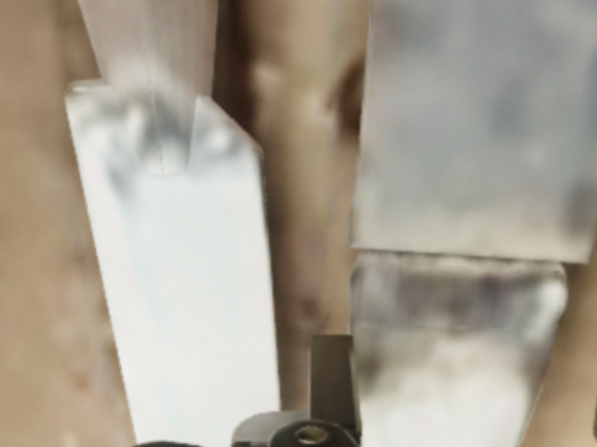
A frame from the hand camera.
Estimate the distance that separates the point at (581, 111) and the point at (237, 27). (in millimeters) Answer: about 61 millimeters
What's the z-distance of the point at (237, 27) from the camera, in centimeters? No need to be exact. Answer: about 16 centimeters
